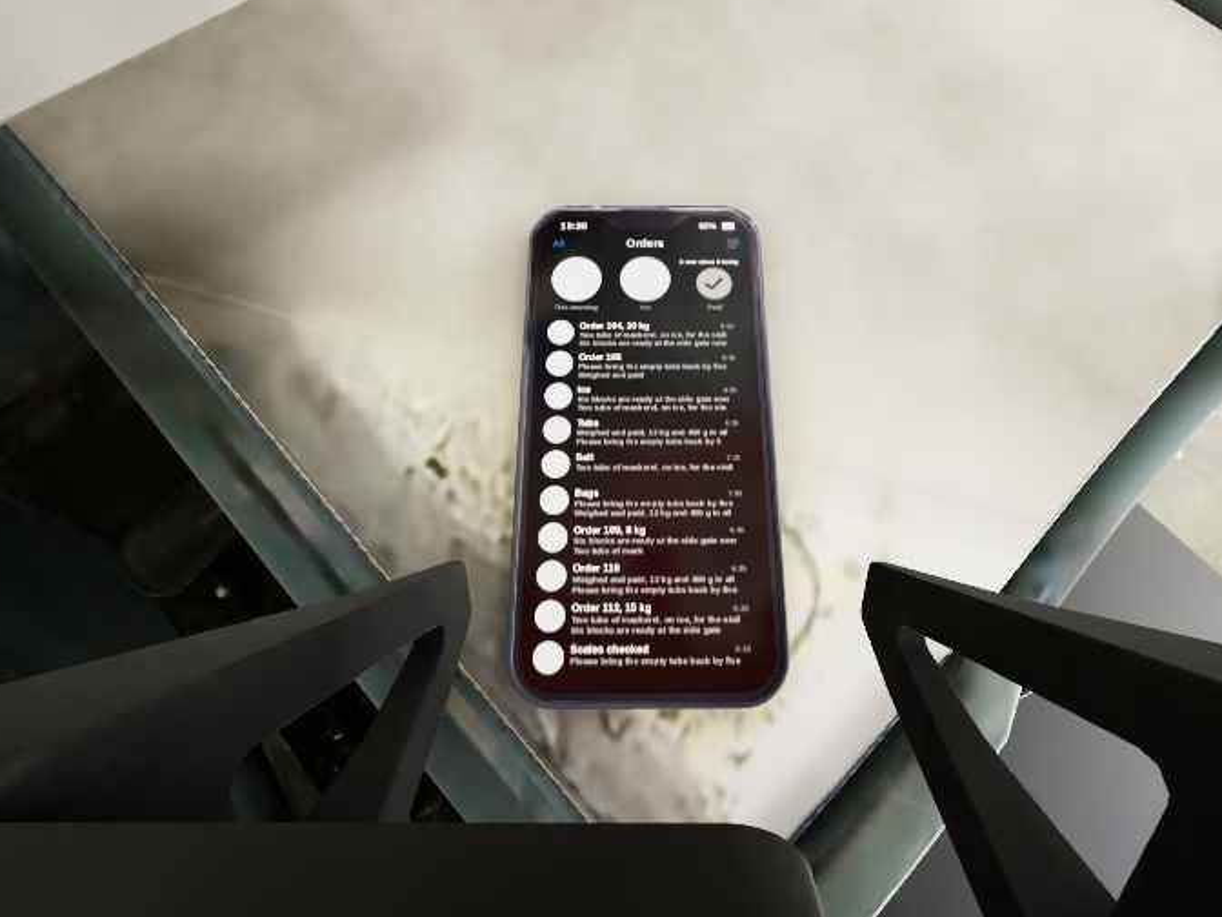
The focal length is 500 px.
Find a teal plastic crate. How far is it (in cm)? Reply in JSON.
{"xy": [50, 219], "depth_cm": 16.2}
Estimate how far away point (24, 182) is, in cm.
16.6
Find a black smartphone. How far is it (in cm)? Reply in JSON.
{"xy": [675, 501], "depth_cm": 13.9}
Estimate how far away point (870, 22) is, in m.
0.20
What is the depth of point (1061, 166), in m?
0.18
